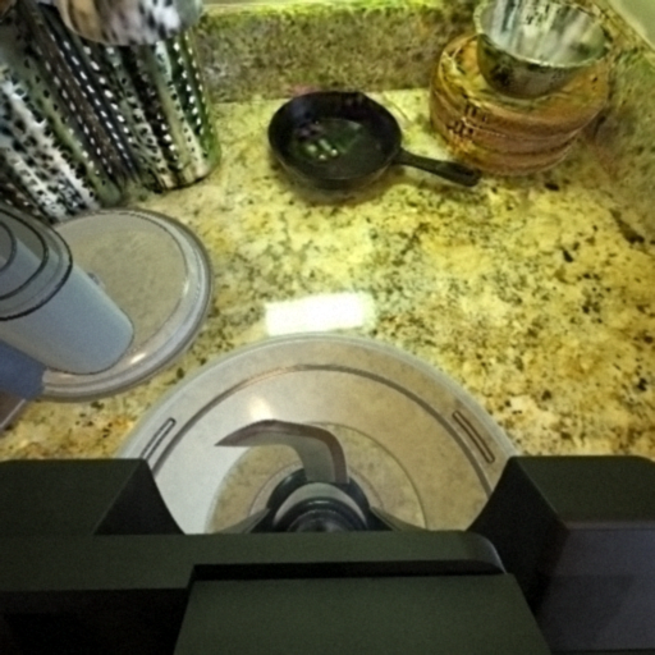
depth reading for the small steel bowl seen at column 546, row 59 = 43.3 centimeters.
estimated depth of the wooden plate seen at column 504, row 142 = 42.0 centimeters.
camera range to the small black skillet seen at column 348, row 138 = 48.5 centimeters.
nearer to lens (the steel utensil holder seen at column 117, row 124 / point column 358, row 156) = The steel utensil holder seen at column 117, row 124.
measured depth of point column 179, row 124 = 37.7 centimeters.
